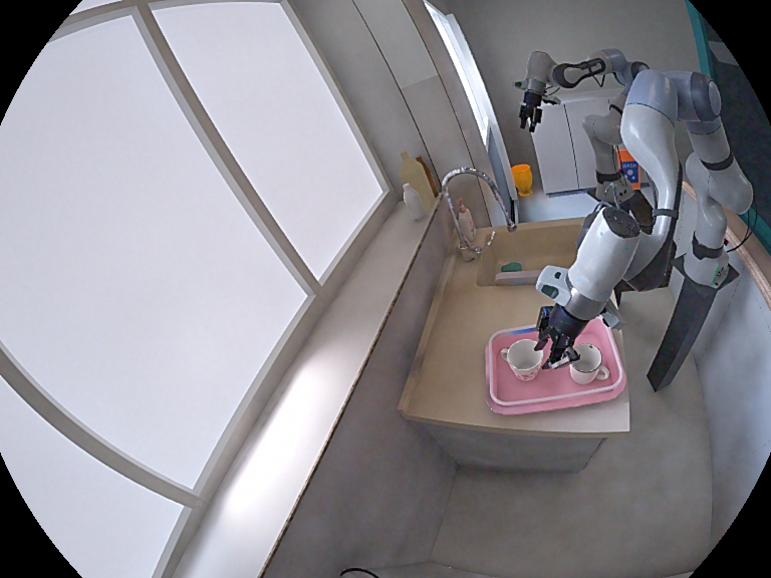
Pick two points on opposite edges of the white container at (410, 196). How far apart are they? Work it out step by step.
True size ≈ 15.0 cm
Opposite edges: (405, 183), (420, 218)
Apparent size = √((420 − 405)² + (218 − 183)²) = 38 px
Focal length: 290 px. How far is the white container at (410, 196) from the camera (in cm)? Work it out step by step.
Depth = focal length × true size / apparent size = 290 × 15.0 / 38 = 114.5 cm
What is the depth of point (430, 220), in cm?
108.2
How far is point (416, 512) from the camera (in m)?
0.80
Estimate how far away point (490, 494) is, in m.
1.02
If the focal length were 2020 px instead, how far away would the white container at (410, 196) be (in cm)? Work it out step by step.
Depth = focal length × true size / apparent size = 2020 × 15.0 / 38 = 797.4 cm
